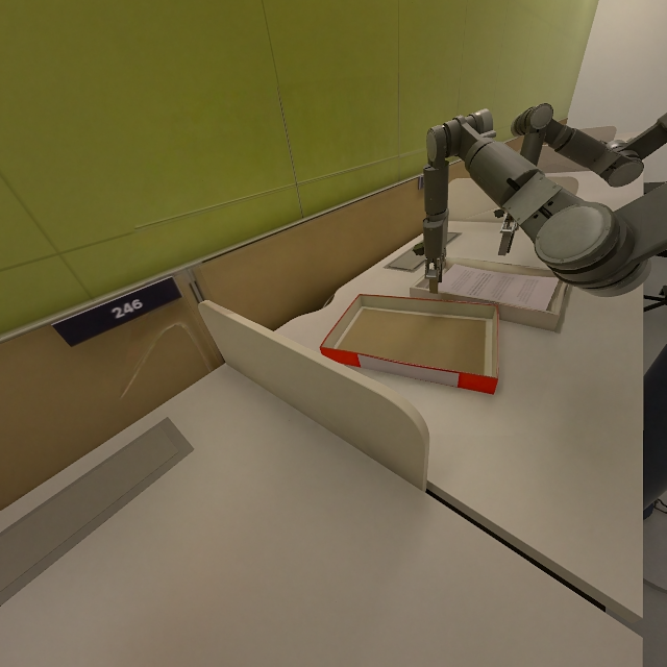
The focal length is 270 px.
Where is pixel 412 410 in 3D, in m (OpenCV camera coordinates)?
(0.095, 0.093, 0.329)

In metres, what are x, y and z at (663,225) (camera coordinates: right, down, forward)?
(0.355, -0.116, 0.292)

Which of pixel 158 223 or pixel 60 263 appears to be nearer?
pixel 60 263

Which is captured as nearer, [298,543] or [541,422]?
[298,543]

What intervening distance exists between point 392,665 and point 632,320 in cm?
82.9

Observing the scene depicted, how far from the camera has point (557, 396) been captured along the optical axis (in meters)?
0.51

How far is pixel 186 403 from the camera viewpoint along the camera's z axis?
63.3 centimetres

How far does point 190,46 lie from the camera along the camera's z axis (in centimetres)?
54.5

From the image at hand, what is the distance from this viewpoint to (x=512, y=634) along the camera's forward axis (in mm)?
283

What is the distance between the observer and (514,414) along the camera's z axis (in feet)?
1.60

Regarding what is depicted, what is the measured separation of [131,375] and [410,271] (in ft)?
3.03

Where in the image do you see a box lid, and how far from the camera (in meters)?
(396, 334), 0.728 meters

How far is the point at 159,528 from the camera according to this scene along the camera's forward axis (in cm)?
41.8

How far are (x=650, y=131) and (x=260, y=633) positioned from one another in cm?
136.1

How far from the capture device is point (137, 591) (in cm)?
35.9

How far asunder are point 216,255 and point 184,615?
64.0 cm

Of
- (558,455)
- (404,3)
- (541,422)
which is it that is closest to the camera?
(558,455)

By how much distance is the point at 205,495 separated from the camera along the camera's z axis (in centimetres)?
45.0
